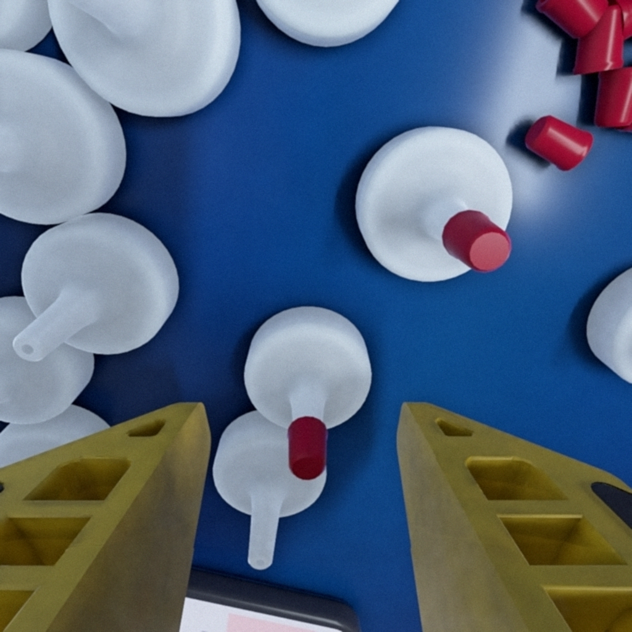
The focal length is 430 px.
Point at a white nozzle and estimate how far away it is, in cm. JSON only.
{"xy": [315, 342], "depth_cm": 10.2}
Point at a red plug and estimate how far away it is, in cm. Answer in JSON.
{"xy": [592, 48], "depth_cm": 8.3}
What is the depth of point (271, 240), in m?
0.10
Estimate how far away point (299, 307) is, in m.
0.11
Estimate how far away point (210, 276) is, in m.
0.11
